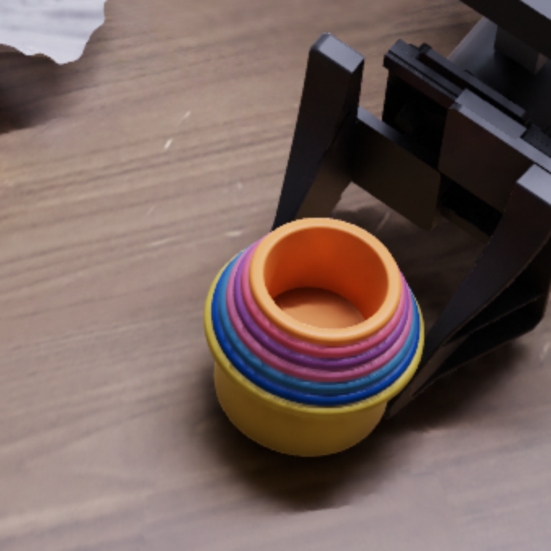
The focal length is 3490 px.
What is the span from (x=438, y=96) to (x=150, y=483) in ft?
0.617

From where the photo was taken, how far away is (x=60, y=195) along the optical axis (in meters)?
1.450

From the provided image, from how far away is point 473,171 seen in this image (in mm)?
1373

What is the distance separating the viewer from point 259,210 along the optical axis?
4.780 feet

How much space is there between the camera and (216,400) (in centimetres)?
139.4

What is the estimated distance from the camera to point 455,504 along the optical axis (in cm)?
137.6

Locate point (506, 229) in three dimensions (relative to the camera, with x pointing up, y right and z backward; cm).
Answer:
(1.8, 8.9, -135.0)

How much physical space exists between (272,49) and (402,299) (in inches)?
8.05

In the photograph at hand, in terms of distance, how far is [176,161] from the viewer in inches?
57.81

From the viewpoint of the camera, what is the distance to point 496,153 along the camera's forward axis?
135.1 cm

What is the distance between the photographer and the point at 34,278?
4.665ft

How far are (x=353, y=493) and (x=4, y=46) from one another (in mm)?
243

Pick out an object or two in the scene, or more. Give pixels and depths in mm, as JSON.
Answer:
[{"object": "orange cup", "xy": [306, 273], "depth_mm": 1377}, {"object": "purple cup", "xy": [293, 356], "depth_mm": 1330}, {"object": "light blue cup", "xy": [246, 353], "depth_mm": 1340}, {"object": "pink cup", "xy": [249, 299], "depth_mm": 1337}]

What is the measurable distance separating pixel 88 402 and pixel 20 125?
145 mm

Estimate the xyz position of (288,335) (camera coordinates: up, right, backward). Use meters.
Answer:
(-0.023, 0.005, -1.329)
